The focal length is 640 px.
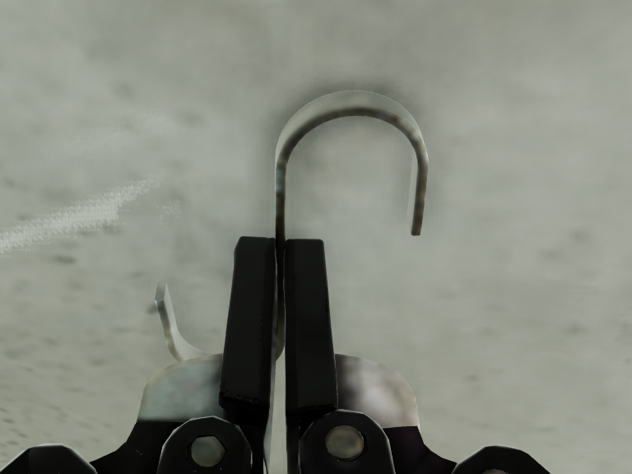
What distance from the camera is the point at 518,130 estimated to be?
120 mm

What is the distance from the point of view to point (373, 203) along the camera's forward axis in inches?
5.15

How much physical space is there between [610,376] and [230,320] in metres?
0.119

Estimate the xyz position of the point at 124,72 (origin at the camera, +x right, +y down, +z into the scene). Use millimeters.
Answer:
(-33, -28, 109)

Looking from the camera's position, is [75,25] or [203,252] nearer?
[75,25]

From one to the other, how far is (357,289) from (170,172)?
5.1cm

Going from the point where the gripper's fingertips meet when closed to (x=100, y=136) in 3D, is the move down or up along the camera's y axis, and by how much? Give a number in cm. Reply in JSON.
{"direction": "up", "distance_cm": 2.5}

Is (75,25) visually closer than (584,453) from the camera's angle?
Yes

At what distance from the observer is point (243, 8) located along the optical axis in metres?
0.102

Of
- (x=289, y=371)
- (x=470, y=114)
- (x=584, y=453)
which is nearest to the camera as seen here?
(x=289, y=371)

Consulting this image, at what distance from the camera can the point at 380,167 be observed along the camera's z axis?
12.5 cm

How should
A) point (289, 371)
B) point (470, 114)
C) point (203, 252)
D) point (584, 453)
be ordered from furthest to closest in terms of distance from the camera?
point (584, 453), point (203, 252), point (470, 114), point (289, 371)

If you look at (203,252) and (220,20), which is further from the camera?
(203,252)

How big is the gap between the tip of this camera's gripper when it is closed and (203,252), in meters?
0.025

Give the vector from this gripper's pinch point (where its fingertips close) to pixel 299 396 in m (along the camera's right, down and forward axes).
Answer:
(0.004, 0.016, -0.032)

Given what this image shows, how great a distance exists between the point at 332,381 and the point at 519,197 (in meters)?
0.062

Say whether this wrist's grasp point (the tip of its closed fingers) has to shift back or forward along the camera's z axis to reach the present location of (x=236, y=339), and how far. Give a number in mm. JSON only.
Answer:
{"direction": "back", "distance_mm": 25}

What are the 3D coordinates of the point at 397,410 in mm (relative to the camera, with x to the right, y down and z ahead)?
(12, 25, 92)

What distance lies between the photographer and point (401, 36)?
0.107 metres

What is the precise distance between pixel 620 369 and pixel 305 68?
12.0cm

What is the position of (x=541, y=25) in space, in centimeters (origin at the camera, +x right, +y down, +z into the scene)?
(3.7, -3.5, 10.6)

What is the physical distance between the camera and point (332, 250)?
5.48 inches

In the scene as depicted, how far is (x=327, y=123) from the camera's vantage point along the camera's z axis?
0.118 metres

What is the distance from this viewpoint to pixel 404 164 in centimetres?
12.4

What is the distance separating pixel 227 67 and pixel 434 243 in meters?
0.059

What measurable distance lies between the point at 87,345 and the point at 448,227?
0.093 metres

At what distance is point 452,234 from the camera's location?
0.450 feet
